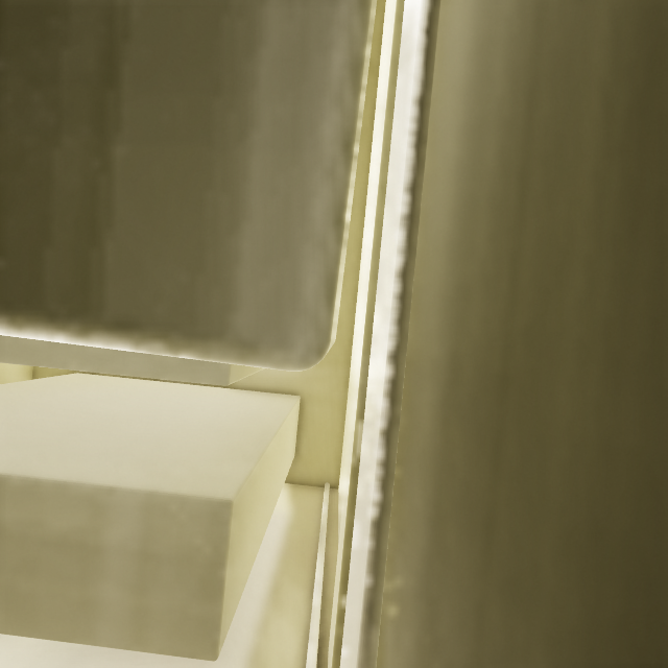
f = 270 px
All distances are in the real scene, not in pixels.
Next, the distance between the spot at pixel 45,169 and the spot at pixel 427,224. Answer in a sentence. The real-world distance between the spot at pixel 45,169 and the spot at pixel 427,224 is approximately 92 millimeters.
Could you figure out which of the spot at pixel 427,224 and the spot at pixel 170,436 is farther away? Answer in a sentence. Of the spot at pixel 427,224 and the spot at pixel 170,436, the one sitting further away is the spot at pixel 170,436.
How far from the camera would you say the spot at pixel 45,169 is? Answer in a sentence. The spot at pixel 45,169 has a depth from the camera of 40 millimeters.
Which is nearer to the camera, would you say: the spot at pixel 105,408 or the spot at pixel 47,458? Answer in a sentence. Checking the spot at pixel 105,408 against the spot at pixel 47,458, the one with less depth is the spot at pixel 47,458.
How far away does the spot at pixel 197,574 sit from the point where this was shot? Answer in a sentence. The picture puts the spot at pixel 197,574 at a depth of 100 millimeters.
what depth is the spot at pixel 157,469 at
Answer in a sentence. Seen from the camera, the spot at pixel 157,469 lies at a depth of 116 millimeters.
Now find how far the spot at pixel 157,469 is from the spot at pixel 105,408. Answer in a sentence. The 3D distance between the spot at pixel 105,408 and the spot at pixel 157,469 comes to 103 millimeters.
